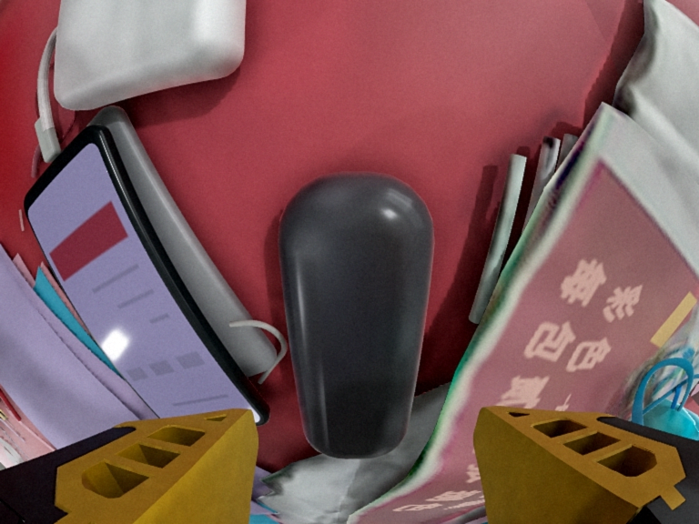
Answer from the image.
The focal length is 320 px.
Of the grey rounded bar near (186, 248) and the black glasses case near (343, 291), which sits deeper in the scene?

the grey rounded bar

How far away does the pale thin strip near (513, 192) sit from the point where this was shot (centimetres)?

9.7 centimeters

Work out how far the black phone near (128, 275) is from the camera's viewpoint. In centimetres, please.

10.8 centimeters

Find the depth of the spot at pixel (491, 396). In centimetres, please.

11.8 centimeters

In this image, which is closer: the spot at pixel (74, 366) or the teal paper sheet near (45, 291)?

the teal paper sheet near (45, 291)

